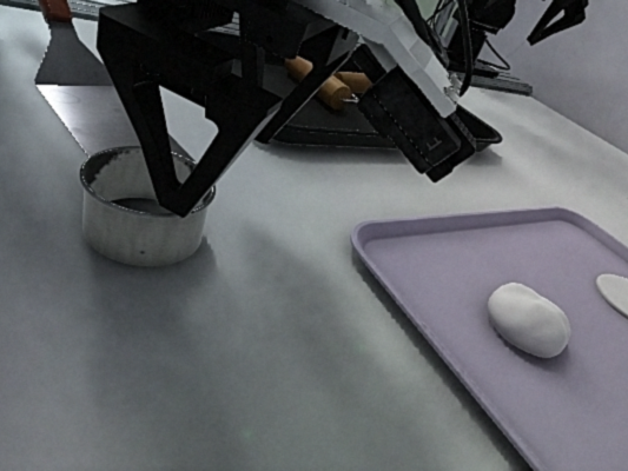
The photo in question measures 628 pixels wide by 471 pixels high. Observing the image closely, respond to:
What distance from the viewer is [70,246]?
0.253m

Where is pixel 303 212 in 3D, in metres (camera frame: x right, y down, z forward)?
(-0.008, -0.017, 0.349)

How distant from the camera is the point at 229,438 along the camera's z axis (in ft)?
0.636

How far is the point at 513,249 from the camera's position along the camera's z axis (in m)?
0.398

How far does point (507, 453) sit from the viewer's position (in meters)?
0.228

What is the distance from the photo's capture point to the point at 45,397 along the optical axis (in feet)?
0.609

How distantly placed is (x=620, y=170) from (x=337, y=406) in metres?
0.716

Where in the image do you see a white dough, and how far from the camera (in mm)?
(546, 334), 281 mm

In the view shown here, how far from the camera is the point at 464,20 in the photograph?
0.210 metres

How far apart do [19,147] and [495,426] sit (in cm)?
32.8

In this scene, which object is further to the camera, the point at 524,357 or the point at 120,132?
the point at 120,132

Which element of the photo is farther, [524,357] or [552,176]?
[552,176]

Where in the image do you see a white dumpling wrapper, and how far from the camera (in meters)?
[616, 287], 0.390 meters

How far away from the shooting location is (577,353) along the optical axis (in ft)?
1.005

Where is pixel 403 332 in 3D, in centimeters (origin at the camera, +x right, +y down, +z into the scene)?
(5.3, 5.7, 27.6)

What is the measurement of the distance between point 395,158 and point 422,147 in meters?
0.286

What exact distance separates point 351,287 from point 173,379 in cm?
12.5

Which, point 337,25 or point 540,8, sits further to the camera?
point 540,8

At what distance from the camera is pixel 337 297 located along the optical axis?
284mm
